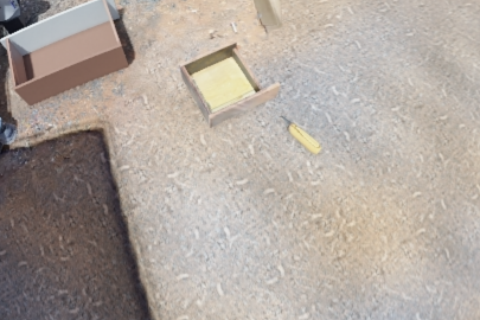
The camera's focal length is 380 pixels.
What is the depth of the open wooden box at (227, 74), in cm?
193.8
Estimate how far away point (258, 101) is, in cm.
187.2
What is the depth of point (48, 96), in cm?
198.0
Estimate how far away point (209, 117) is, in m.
1.798
